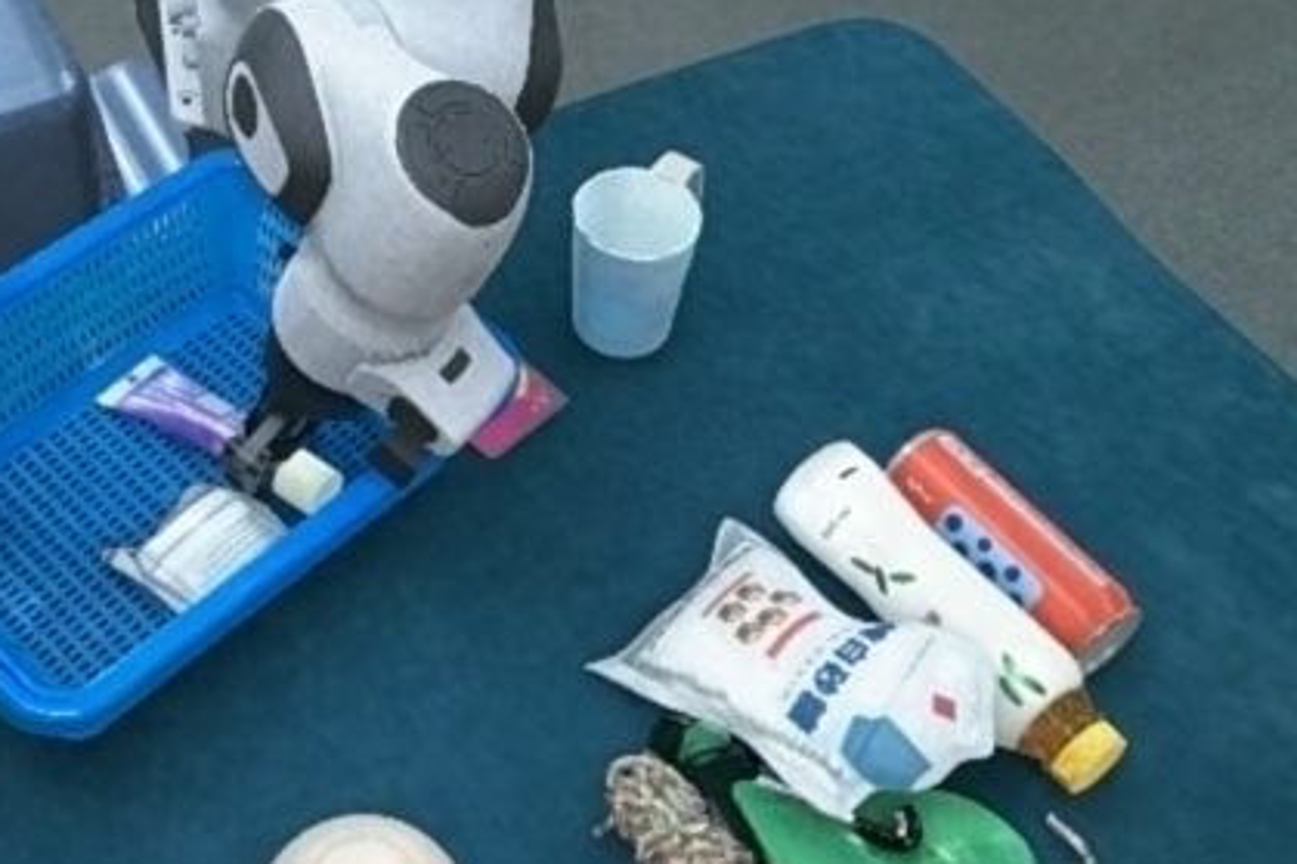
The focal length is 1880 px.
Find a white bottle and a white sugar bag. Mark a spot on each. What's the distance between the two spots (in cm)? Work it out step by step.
White bottle: pixel (1035, 679), depth ≈ 97.7 cm
White sugar bag: pixel (759, 624), depth ≈ 102.9 cm
Gap across the image ≈ 13.4 cm
Depth gap = 102.9 − 97.7 = 5.2 cm
Distance = √(gap across the image² + depth gap²) = √(13.4² + 5.2²) = 14.4 cm
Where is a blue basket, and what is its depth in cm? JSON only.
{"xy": [10, 685], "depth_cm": 92.8}
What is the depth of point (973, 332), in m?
1.232
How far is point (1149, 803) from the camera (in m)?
0.995
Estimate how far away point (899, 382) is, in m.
1.201
